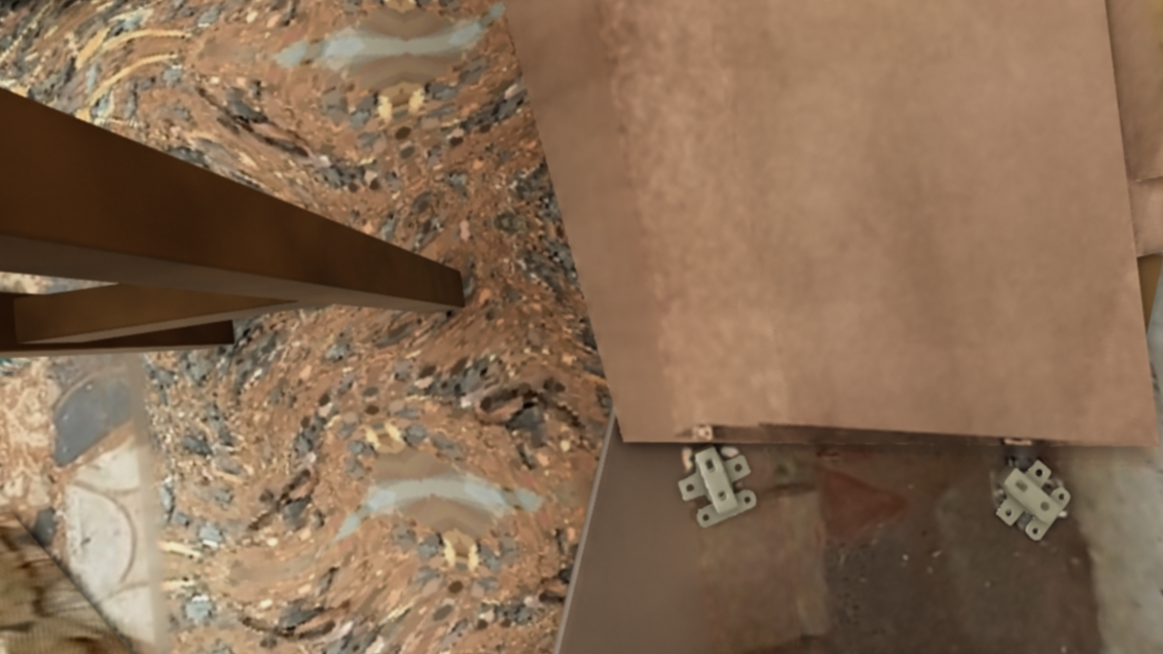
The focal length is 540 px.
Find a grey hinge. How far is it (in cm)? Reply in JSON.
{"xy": [723, 500], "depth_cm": 42.3}
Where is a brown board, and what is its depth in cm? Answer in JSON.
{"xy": [736, 268], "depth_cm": 42.1}
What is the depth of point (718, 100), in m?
0.425
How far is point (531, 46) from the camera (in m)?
0.430
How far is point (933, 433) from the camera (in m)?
0.415
